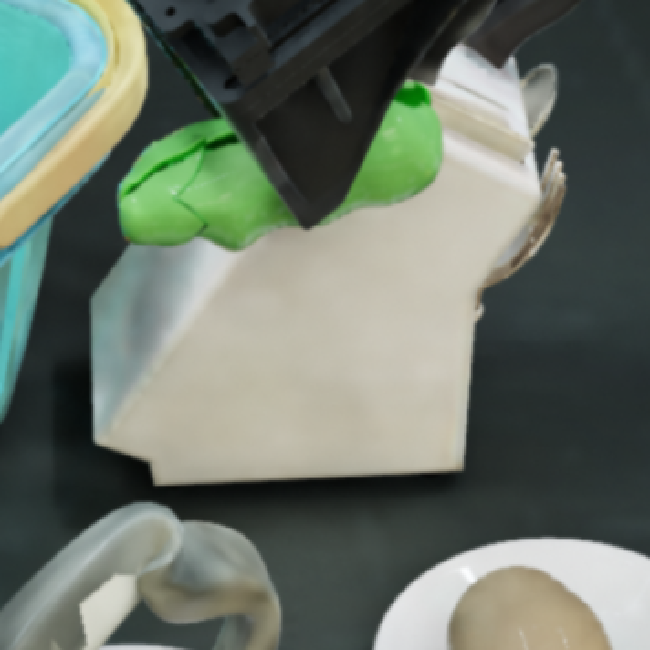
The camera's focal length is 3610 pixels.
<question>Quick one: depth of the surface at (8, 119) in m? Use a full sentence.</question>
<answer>The estimated depth of the surface at (8, 119) from the camera is 1.047 meters.</answer>
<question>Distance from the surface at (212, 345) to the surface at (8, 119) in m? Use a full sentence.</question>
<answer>Measured point to point, the surface at (8, 119) and the surface at (212, 345) are 0.094 meters apart.</answer>
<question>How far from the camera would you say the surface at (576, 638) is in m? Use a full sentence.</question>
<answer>Relative to the camera, the surface at (576, 638) sits at a depth of 0.932 meters.</answer>
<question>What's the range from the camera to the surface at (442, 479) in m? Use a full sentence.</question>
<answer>The z-distance from the camera to the surface at (442, 479) is 1.056 meters.</answer>
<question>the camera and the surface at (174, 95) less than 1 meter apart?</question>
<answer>No.</answer>
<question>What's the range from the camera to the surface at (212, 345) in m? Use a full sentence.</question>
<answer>The depth of the surface at (212, 345) is 1.017 meters.</answer>
